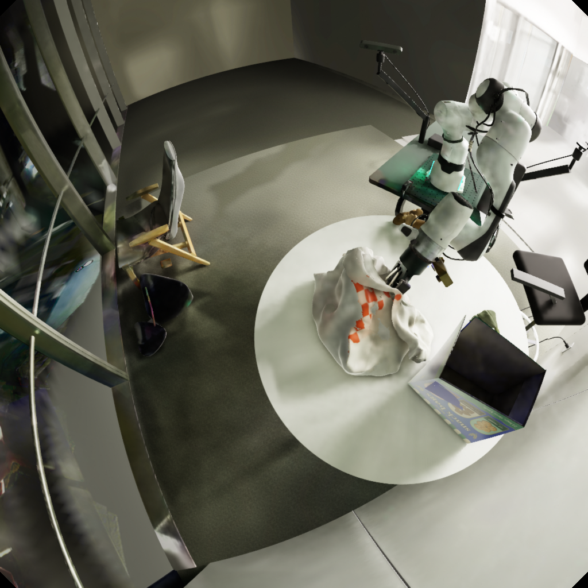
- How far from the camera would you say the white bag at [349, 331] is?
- roughly 659 millimetres
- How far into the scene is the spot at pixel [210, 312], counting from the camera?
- roughly 2072 millimetres
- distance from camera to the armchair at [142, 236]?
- roughly 1771 millimetres
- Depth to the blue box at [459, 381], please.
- roughly 659 millimetres
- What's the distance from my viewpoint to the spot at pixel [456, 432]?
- roughly 588 millimetres
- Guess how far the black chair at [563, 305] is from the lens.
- roughly 964 millimetres
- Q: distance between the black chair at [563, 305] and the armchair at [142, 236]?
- roughly 2651 millimetres
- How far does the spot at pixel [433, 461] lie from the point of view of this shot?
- roughly 559 millimetres
